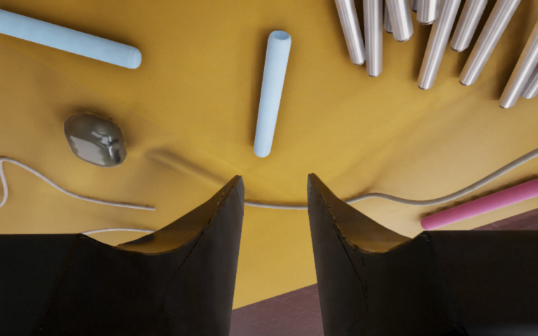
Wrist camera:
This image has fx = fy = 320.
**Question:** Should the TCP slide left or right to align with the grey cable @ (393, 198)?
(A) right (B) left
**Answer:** (A) right

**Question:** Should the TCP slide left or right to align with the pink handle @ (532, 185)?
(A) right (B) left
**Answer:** (A) right

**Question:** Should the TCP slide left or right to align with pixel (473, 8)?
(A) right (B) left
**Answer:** (A) right

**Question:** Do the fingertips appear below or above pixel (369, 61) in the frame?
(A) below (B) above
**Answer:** (A) below

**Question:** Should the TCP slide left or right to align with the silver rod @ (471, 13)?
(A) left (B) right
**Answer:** (B) right

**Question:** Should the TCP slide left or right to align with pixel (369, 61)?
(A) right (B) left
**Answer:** (A) right

